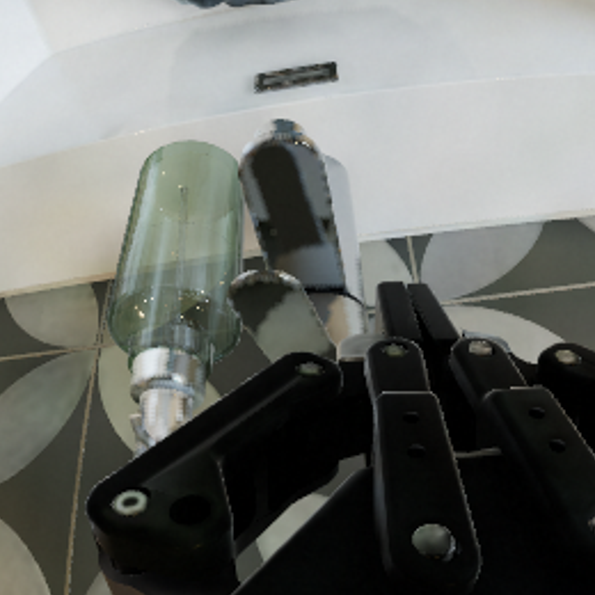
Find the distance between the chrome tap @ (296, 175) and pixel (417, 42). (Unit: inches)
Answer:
6.6 inches
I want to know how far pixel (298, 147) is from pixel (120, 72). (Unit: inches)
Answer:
8.7 inches
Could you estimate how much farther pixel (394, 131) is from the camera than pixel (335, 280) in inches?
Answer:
2.5 inches
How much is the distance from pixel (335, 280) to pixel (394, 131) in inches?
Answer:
4.6 inches
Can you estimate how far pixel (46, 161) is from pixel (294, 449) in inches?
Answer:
12.3 inches
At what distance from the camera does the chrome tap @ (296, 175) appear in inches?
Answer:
9.7 inches
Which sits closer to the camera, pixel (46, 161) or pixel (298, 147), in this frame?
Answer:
pixel (298, 147)
